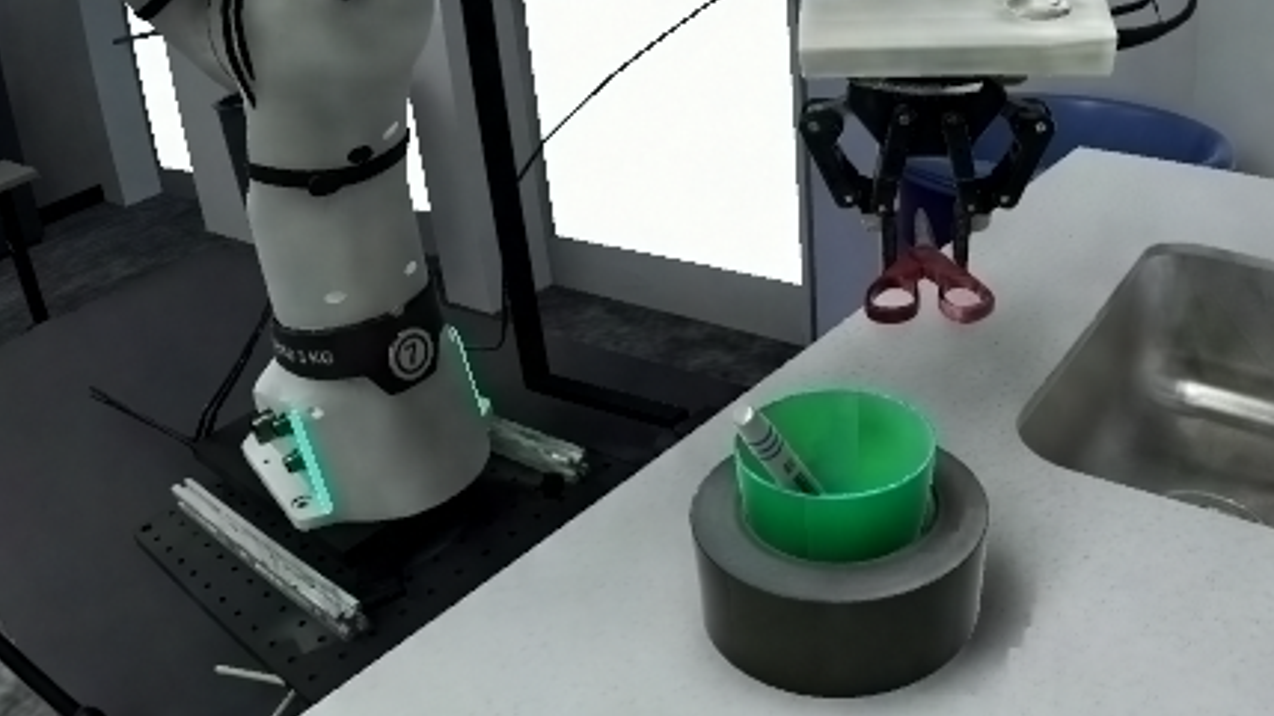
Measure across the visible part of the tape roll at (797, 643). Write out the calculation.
Actual span ≈ 10.8 cm
Edge pixels: (698, 580), (982, 568)
Apparent span = √((982 - 698)² + (580 - 568)²) = 284 px
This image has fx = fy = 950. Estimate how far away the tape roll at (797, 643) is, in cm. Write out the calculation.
Depth = focal length · actual span / apparent span = 950 · 10.8 / 284 = 36.1 cm
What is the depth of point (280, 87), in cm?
45.0
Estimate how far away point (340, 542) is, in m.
0.59
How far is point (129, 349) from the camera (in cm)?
107.0
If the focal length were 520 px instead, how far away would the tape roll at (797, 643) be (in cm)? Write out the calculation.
Depth = focal length · actual span / apparent span = 520 · 10.8 / 284 = 19.8 cm
